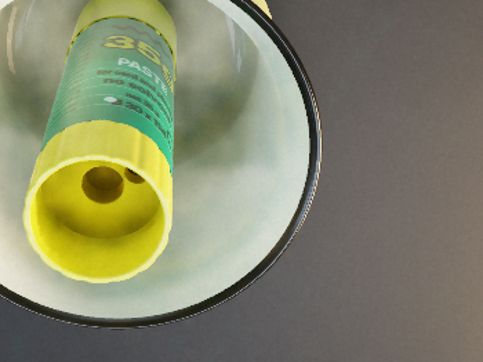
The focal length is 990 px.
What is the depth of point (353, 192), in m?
0.332
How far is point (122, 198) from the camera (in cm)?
21.2
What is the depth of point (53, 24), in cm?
29.5
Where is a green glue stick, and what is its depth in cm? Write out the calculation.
Location: (117, 133)
Edges: (44, 134), (172, 166)
Apparent size = √((172 − 44)² + (166 − 134)²) = 132 px
True size ≈ 2.8 cm
Distance = focal length × true size / apparent size = 990 × 2.8 / 132 = 21.0 cm
